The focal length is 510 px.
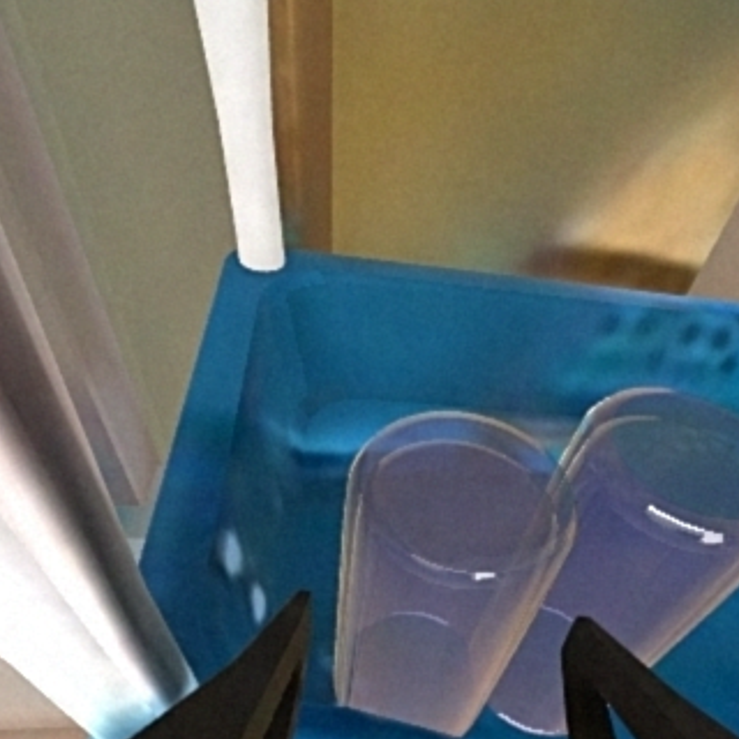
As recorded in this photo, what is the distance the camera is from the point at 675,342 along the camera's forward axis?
35.7cm

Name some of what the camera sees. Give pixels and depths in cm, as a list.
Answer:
- clear glass (497,530): 11.6 cm

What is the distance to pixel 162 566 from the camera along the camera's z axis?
163 millimetres

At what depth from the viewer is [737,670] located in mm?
200

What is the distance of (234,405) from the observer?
0.776 feet

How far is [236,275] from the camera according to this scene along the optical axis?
0.329m

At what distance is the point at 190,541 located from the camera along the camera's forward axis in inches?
6.80
